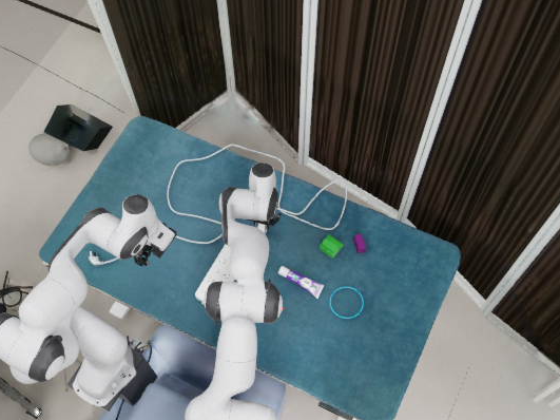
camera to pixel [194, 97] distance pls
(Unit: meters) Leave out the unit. 3.44
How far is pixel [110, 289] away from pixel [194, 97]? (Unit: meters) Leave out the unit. 1.27
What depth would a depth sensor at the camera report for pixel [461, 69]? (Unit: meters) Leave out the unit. 2.26
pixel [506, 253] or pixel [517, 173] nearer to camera pixel [517, 173]
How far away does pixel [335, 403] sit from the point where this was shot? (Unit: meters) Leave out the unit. 2.32
